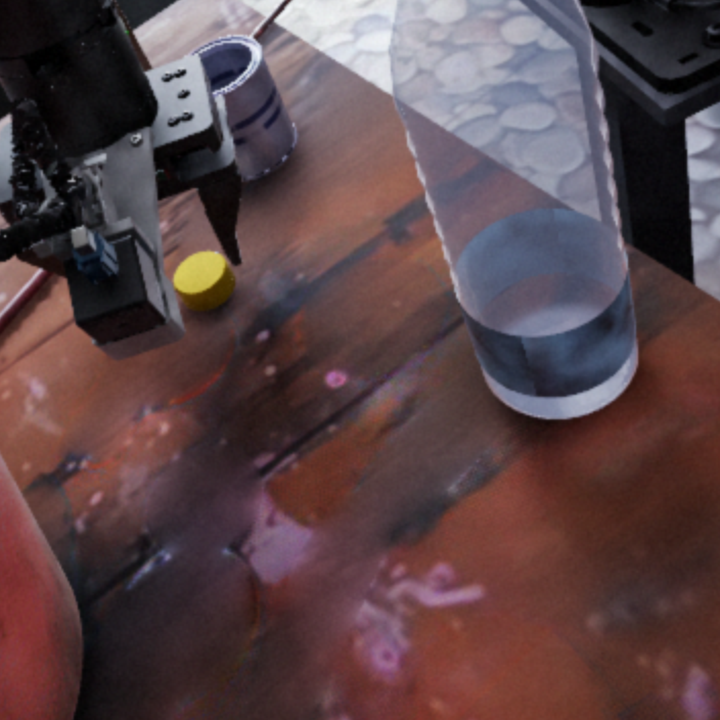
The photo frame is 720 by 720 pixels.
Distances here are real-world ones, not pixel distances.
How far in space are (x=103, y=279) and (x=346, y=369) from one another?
147 millimetres

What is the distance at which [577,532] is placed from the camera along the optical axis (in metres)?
0.38

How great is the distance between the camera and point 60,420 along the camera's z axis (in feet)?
1.57

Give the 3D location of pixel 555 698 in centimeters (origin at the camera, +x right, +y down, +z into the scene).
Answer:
(6.3, 11.2, 34.7)

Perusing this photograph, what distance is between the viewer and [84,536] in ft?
1.43

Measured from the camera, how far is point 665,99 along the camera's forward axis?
0.48m

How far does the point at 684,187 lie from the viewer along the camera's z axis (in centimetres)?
65.7

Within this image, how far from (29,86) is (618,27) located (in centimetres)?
31.1

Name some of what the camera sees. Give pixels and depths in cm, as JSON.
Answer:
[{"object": "yellow bottle cap", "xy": [203, 275], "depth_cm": 49.3}, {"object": "water bottle", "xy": [506, 244], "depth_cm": 31.8}]

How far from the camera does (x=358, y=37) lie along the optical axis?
71.74 inches

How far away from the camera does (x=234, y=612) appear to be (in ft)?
1.29

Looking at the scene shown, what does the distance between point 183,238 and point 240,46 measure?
114 millimetres

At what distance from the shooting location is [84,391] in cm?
48.7

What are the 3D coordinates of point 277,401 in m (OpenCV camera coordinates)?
(-0.040, 0.019, 0.450)
